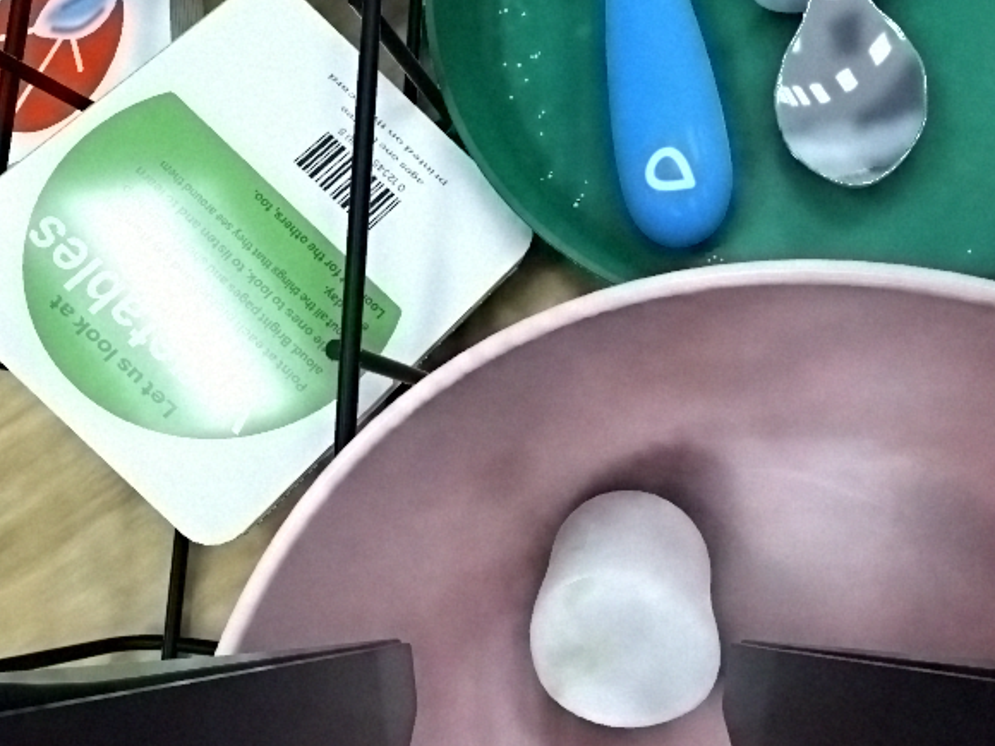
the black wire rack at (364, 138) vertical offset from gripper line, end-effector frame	up 0.06 meters
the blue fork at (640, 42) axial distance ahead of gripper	0.10 meters
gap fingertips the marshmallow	0.02 meters
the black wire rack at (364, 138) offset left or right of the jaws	left 0.04 meters
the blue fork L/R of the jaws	right
